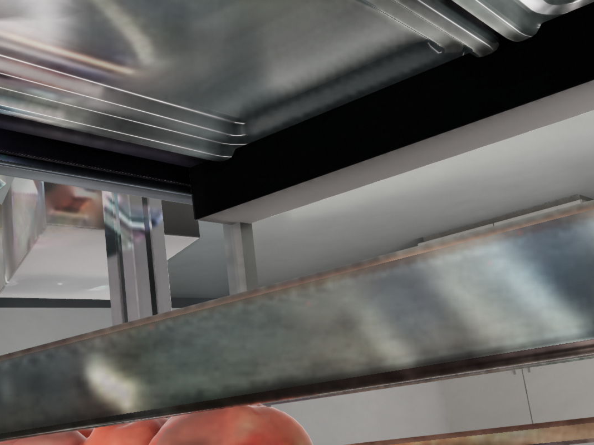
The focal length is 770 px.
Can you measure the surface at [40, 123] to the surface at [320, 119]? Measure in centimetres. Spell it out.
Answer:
Fifteen centimetres
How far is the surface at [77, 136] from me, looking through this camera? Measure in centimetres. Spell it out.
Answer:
Forty-three centimetres
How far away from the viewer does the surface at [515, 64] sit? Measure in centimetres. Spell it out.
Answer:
Thirty-seven centimetres
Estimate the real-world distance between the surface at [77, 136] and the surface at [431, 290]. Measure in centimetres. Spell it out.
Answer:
Thirty-eight centimetres
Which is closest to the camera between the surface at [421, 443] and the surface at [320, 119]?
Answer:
The surface at [421, 443]
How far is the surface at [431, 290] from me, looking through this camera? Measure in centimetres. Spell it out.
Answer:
Eight centimetres
